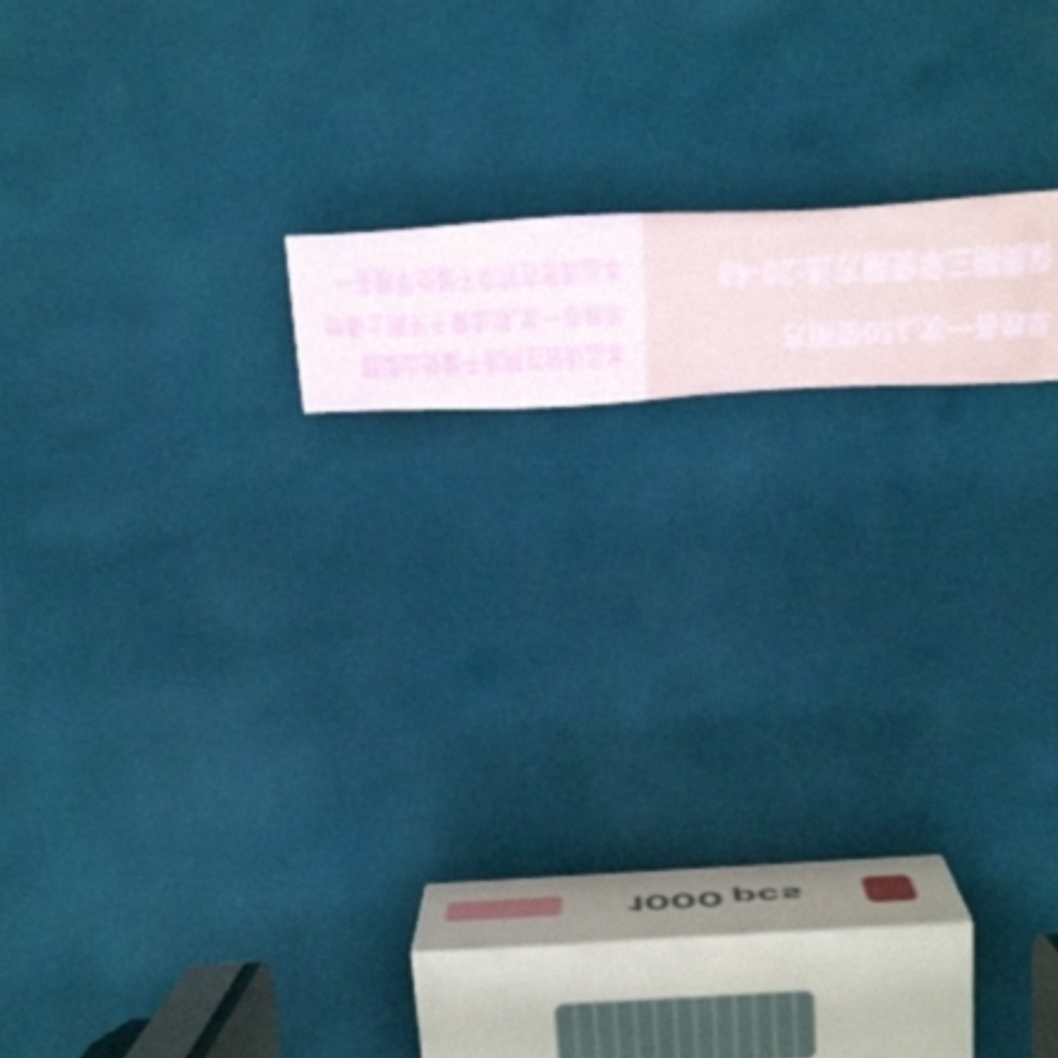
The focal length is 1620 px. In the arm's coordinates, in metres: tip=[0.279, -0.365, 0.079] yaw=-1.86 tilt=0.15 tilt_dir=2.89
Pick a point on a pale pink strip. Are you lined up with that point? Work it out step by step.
Pale pink strip: at (386, 288)
Spot straight below the gripper: (650, 990)
Gap right in the picture ~ -0.021 m
Gap up in the picture ~ 0.069 m
Picture right, in the arm's axes = (cos(yaw), sin(yaw)) = (cos(-1.86), sin(-1.86)) = (-0.285, -0.958)
Picture up, in the arm's axes = (-sin(yaw), cos(yaw)) = (0.958, -0.285)
Move = gap right * picture right + gap up * picture up = -0.021 * (-0.285, -0.958) + 0.069 * (0.958, -0.285) = (0.072, 0.000) m
Goal = tip + move = (0.279, -0.365) + (0.072, 0.000) = (0.351, -0.365) m
Length of the move = sqrt(0.072**2 + 0.000**2) = 0.072 m
Lined up (within 0.02 m)? 0.072 >= 0.02, so no
